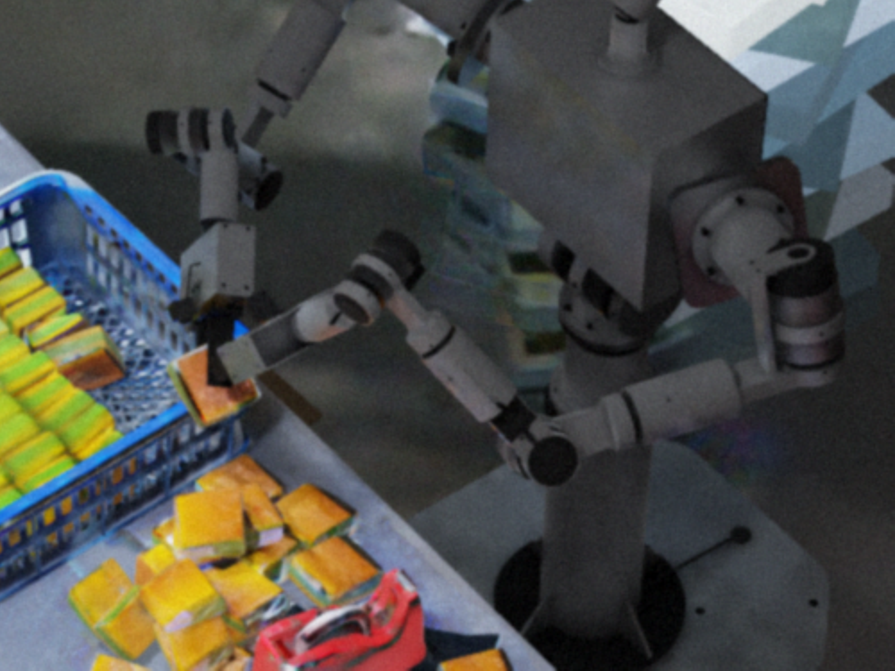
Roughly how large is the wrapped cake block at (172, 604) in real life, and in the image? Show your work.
Physical span ≈ 7.6 cm
Endpoints: (152, 618), (209, 580)
Span in the image = sqrt((209 - 152)^2 + (618 - 580)^2) = 69 px
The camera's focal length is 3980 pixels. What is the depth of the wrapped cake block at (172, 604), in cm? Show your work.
Depth = focal length * physical span / span in the image = 3980 * 7.6 / 69 = 438.4 cm
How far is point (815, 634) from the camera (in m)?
5.137
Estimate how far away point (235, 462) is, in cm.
464.4
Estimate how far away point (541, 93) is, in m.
4.532
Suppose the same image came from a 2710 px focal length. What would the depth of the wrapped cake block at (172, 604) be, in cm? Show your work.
Depth = focal length * physical span / span in the image = 2710 * 7.6 / 69 = 298.5 cm
